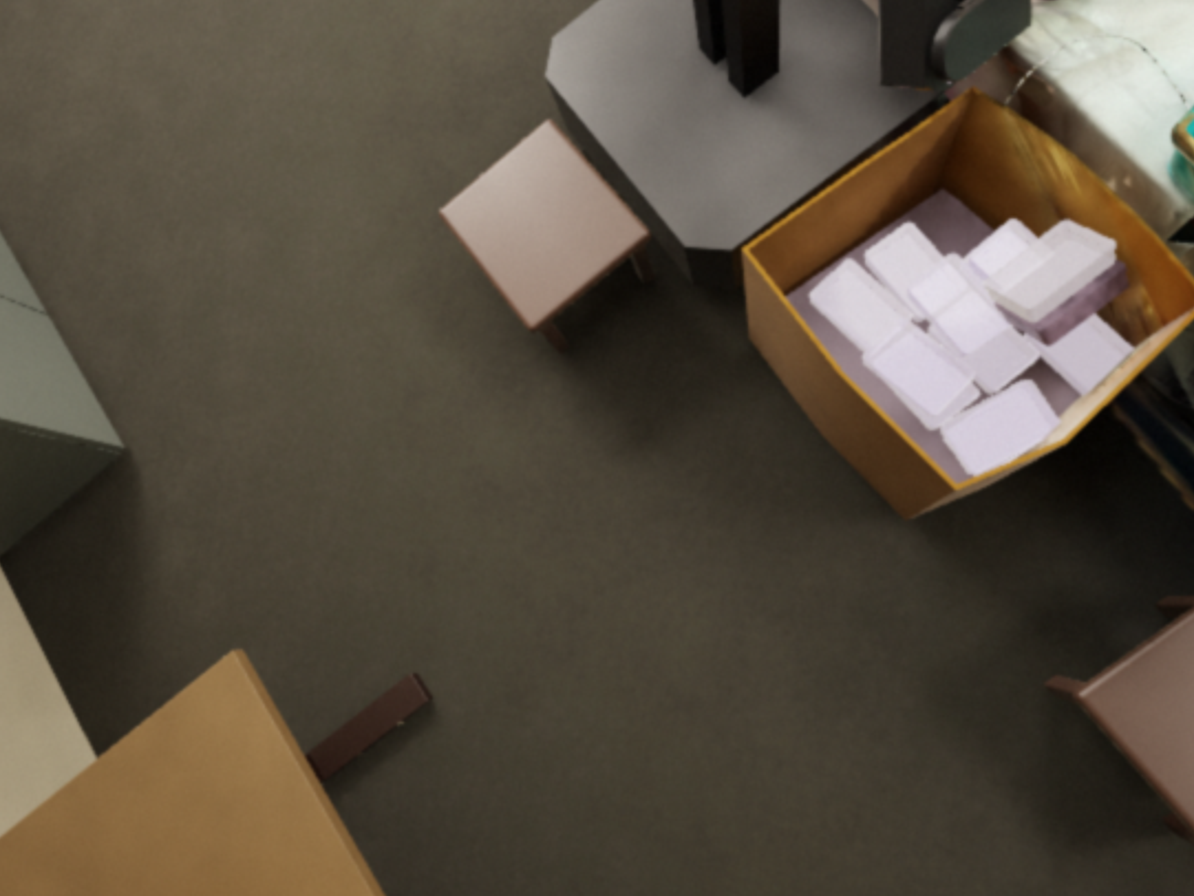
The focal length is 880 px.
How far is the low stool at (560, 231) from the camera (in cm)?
170.8
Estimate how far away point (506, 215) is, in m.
1.771
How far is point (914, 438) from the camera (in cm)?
154.6
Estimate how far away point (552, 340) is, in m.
1.864
